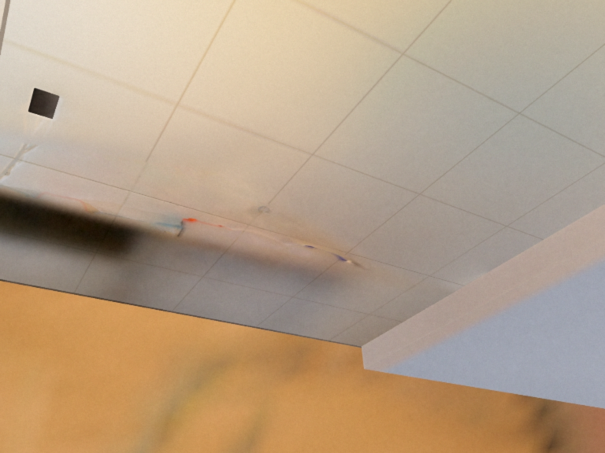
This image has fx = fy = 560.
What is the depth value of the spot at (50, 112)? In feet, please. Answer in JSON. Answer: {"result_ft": 5.8}
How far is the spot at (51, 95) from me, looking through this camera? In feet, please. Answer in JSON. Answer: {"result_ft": 5.6}
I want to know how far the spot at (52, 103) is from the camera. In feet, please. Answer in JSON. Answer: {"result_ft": 5.7}
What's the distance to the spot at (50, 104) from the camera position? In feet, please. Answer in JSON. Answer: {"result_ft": 5.8}
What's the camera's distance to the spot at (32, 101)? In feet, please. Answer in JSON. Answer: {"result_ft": 5.7}
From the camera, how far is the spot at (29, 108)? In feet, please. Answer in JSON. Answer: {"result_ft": 5.8}
